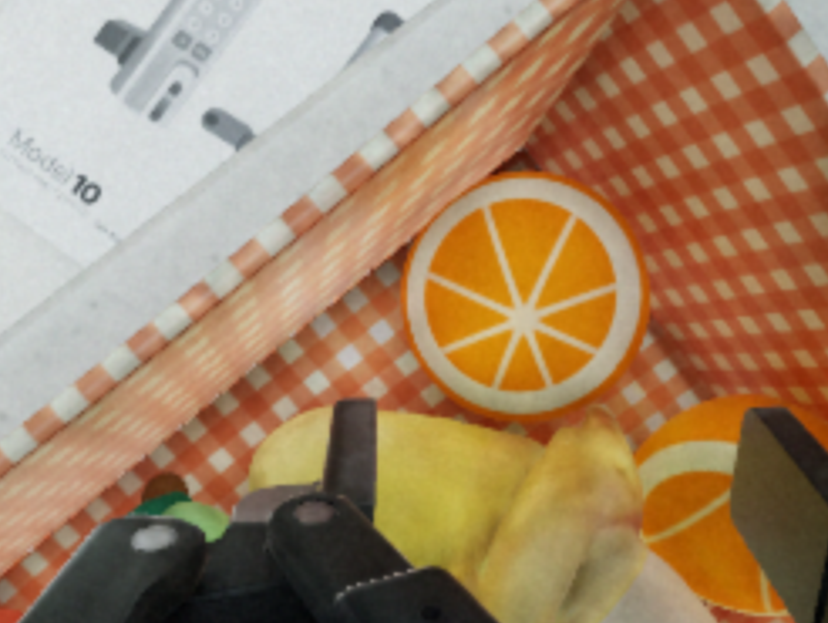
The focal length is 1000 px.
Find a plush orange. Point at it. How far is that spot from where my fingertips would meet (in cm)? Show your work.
Where the fingertips would meet: at (551, 440), depth ≈ 17.4 cm
Plush orange: at (543, 328), depth ≈ 21.4 cm
Forward = object depth − fingertip depth = 21.4 − 17.4 = 4.0 cm
Right of the fingertips ≈ 0.3 cm
Down from the fingertips ≈ -2.3 cm
Total distance = √(forward² + right² + down²) = √(4.0² + 0.3² + (-2.3)²) = 4.6 cm
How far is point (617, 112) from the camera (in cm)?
21.4
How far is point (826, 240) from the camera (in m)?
0.190
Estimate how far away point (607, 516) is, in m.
0.206
